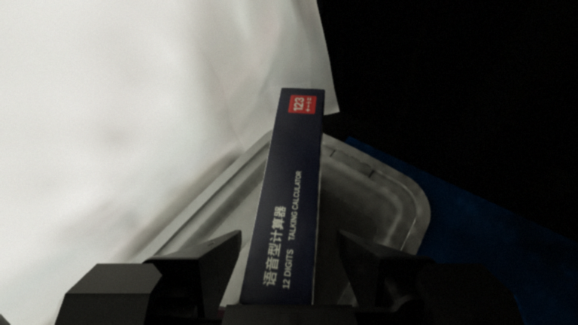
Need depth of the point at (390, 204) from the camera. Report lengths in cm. 32.1 centimetres
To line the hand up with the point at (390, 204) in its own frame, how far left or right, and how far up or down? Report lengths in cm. right 12.0 centimetres and down 2.9 centimetres
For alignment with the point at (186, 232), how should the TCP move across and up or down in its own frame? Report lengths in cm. left 11.6 centimetres and down 5.4 centimetres
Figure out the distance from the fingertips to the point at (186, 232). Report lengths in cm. 15.8 centimetres
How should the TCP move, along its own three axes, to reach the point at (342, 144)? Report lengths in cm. right 7.0 centimetres, up 3.0 centimetres and forward 16.9 centimetres
